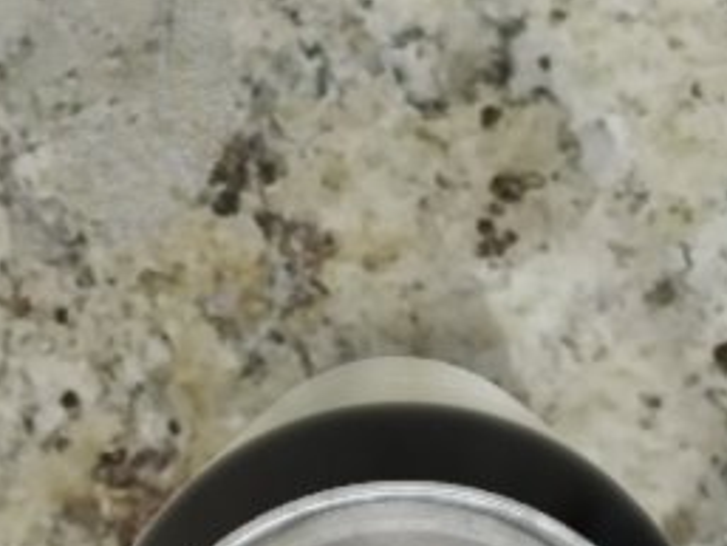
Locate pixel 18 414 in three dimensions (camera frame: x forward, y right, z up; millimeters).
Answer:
(227, -66, -27)

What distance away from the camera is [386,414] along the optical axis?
11.6cm

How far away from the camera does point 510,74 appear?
0.226 meters

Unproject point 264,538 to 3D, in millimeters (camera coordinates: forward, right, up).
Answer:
(108, -9, -24)

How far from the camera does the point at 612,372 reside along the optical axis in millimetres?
224

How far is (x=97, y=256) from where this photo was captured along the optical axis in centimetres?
22.7

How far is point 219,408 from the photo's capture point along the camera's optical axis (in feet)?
0.741

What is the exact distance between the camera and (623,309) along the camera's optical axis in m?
0.225

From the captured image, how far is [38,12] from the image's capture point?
0.228m

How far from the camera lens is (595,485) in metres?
0.114

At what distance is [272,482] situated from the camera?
111mm
